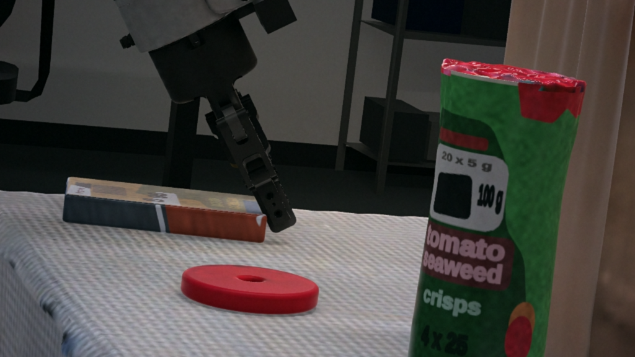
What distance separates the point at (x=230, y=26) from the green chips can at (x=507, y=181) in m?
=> 0.66 metres
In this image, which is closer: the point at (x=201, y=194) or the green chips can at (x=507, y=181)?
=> the green chips can at (x=507, y=181)
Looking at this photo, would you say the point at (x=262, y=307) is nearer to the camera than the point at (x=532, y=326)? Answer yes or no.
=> no
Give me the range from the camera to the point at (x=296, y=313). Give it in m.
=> 1.40 metres
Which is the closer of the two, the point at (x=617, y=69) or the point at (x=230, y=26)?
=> the point at (x=617, y=69)
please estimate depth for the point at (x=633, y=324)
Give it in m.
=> 1.11 metres
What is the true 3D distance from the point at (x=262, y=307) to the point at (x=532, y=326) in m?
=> 0.39 metres
